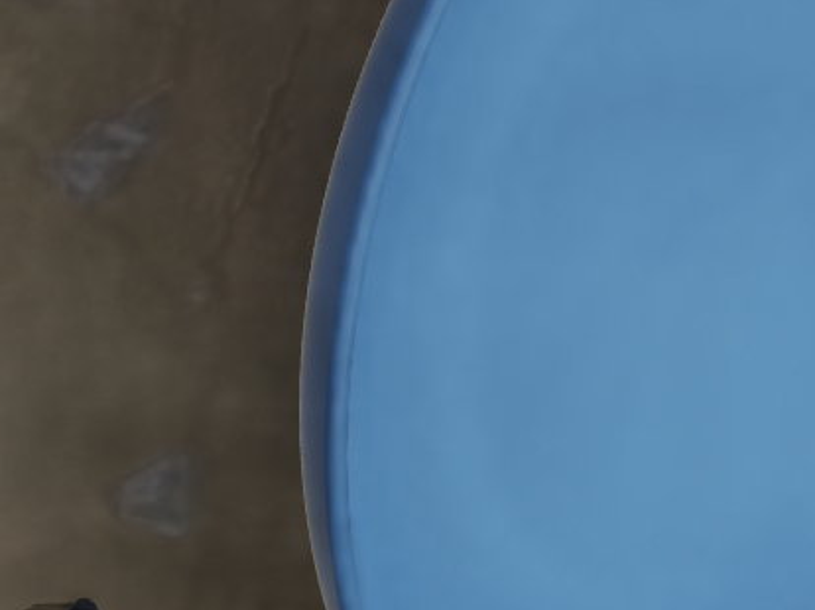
Operator: Forward gap along the gripper's axis between gripper tips and the surface at (40,89)?
Robot: 6.0 in
Operator: How distant is the surface at (601,130) from the gripper fingertips?
Robot: 4.1 in
Operator: How far laterally do the gripper fingers have to travel to be aligned with the surface at (40,89)?
Robot: left by 2.2 in
